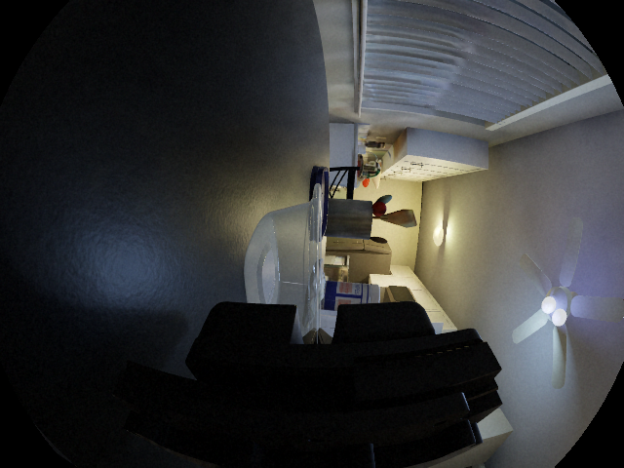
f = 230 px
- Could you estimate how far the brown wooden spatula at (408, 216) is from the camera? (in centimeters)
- 67 cm.
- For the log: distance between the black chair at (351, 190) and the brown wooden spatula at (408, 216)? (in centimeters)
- 89 cm.
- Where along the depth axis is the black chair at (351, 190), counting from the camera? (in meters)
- 1.52 m.
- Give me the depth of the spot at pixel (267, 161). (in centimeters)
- 23 cm.
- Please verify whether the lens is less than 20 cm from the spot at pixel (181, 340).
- Yep.
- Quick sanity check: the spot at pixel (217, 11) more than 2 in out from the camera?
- Yep.
